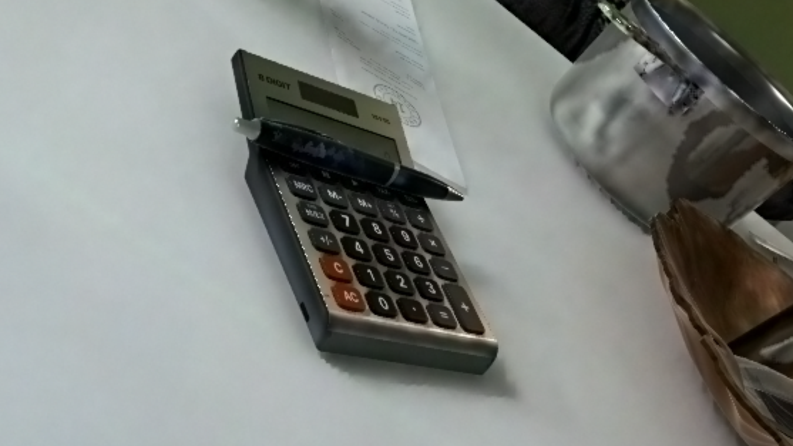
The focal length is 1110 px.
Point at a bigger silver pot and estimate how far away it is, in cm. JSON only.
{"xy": [686, 126], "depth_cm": 70.0}
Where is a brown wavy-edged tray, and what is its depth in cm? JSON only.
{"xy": [712, 292], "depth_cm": 67.5}
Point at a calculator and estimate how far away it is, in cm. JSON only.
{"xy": [328, 242], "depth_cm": 43.7}
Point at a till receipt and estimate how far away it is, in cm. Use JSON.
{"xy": [379, 70], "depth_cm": 64.6}
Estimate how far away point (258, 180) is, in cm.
45.5
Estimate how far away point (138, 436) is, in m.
0.327
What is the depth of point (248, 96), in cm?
47.2
